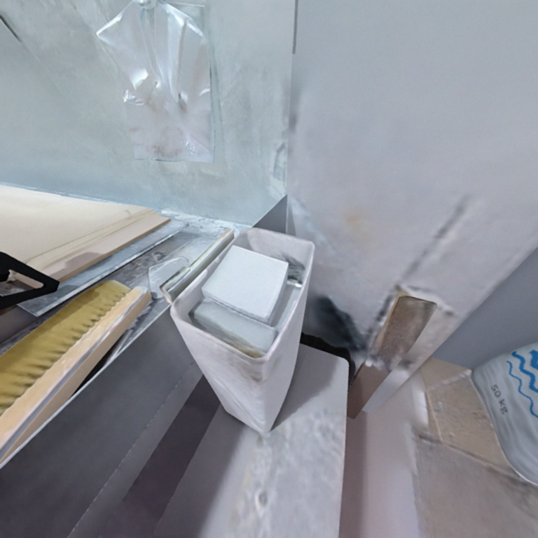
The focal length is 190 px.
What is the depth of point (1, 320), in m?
0.240
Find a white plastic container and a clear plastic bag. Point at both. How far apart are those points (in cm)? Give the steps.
White plastic container: pixel (252, 382), depth ≈ 16.2 cm
Clear plastic bag: pixel (148, 34), depth ≈ 33.2 cm
Difference across the image ≈ 53.1 cm
Depth difference = 33.2 - 16.2 = 17.0 cm
Total distance = √(difference across the image² + depth difference²) = √(53.1² + 17.0²) = 55.8 cm
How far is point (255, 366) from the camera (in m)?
0.141
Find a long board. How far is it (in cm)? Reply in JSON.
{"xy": [85, 277], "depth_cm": 28.5}
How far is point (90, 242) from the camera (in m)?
0.342
